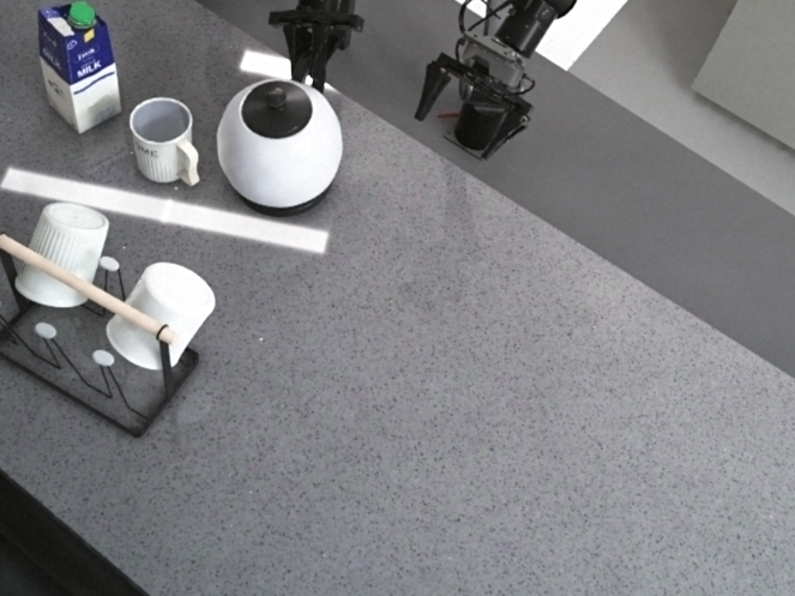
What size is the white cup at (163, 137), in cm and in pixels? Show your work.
True size ≈ 12.0 cm
Edges: (157, 98), (170, 182)
Size in pixels = √((170 - 157)² + (182 - 98)²) = 85 px
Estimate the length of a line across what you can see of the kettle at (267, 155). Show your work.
True size ≈ 16.8 cm
Edges: (229, 178), (335, 114)
Size in pixels = √((335 - 229)² + (178 - 114)²) = 124 px
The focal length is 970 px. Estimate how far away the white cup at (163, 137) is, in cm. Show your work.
Distance = focal length × true size / size in pixels = 970 × 12.0 / 85 = 136.9 cm
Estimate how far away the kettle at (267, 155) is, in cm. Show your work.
Distance = focal length × true size / size in pixels = 970 × 16.8 / 124 = 131.4 cm
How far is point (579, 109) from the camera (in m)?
1.713
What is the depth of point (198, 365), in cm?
122.2
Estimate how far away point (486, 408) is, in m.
1.256
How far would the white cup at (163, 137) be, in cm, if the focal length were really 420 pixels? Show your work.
Distance = focal length × true size / size in pixels = 420 × 12.0 / 85 = 59.3 cm
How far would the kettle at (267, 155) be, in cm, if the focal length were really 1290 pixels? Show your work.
Distance = focal length × true size / size in pixels = 1290 × 16.8 / 124 = 174.8 cm
